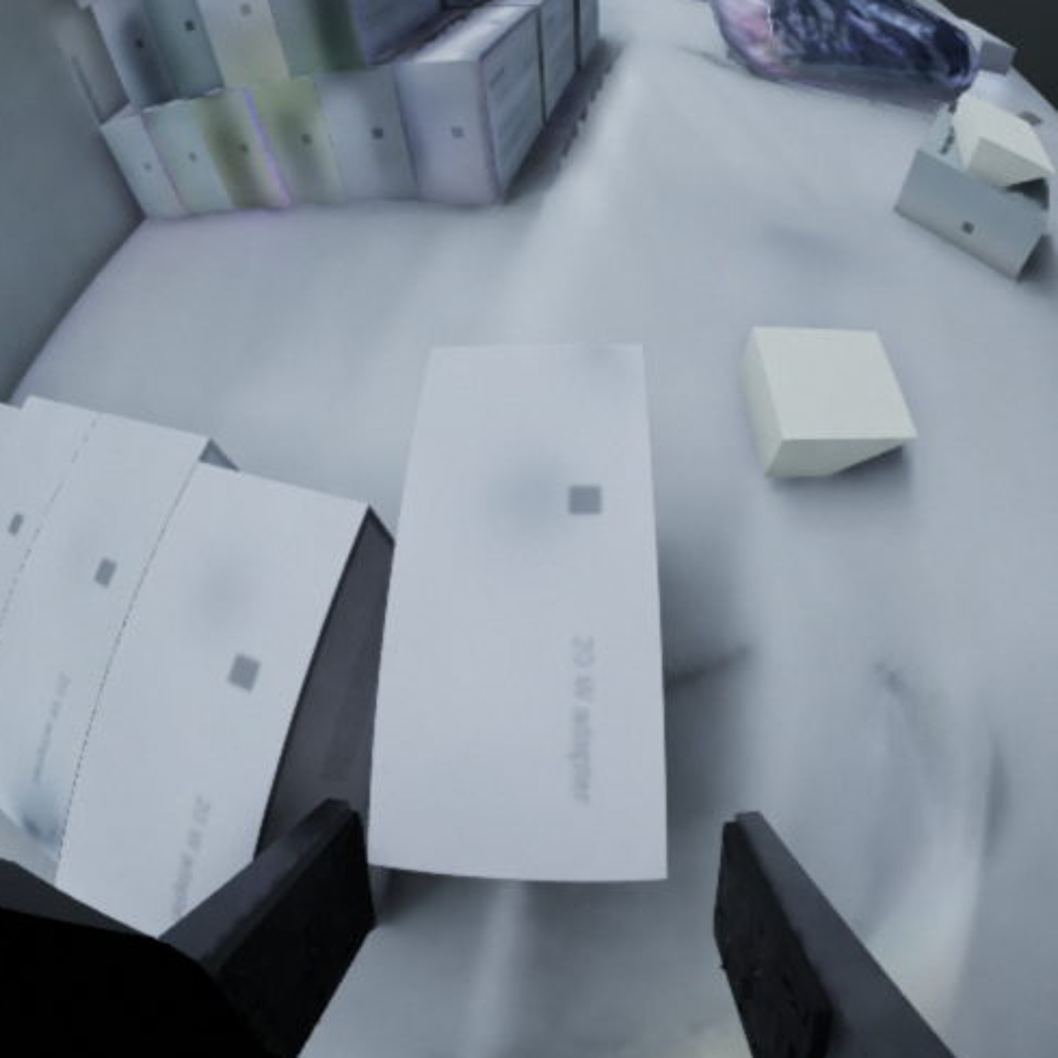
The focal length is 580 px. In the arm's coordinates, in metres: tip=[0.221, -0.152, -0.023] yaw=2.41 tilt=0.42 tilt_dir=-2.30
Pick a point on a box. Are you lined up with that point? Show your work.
Box: pixel (552, 647)
Going straight down, the gripper lands at: (560, 840)
Gap right in the picture ≈ 0.002 m
Gap up in the picture ≈ 0.038 m
Picture right, in the arm's axes = (cos(yaw), sin(yaw)) = (cos(2.41), sin(2.41)) = (-0.744, 0.668)
Picture up, in the arm's axes = (-sin(yaw), cos(yaw)) = (-0.668, -0.744)
Move = gap right × picture right + gap up × picture up = 0.002 × (-0.744, 0.668) + 0.038 × (-0.668, -0.744) = (-0.027, -0.027) m
Goal = tip + move = (0.221, -0.152) + (-0.027, -0.027) = (0.194, -0.179) m
Length of the move = √((-0.027)² + (-0.027)²) = 0.038 m
Lined up (within 0.02 m)? 0.038 ≥ 0.02, so no
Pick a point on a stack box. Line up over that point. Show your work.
Stack box: pixel (442, 113)
Going straight down, the gripper lands at: (560, 840)
Gap right in the picture ≈ -0.061 m
Gap up in the picture ≈ 0.277 m
Picture right, in the arm's axes = (cos(yaw), sin(yaw)) = (cos(2.41), sin(2.41)) = (-0.744, 0.668)
Picture up, in the arm's axes = (-sin(yaw), cos(yaw)) = (-0.668, -0.744)
Move = gap right × picture right + gap up × picture up = -0.061 × (-0.744, 0.668) + 0.277 × (-0.668, -0.744) = (-0.140, -0.247) m
Goal = tip + move = (0.221, -0.152) + (-0.140, -0.247) = (0.081, -0.399) m
Length of the move = √((-0.140)² + (-0.247)²) = 0.284 m
Already lined up (within 0.02 m)? 0.284 ≥ 0.02, so no
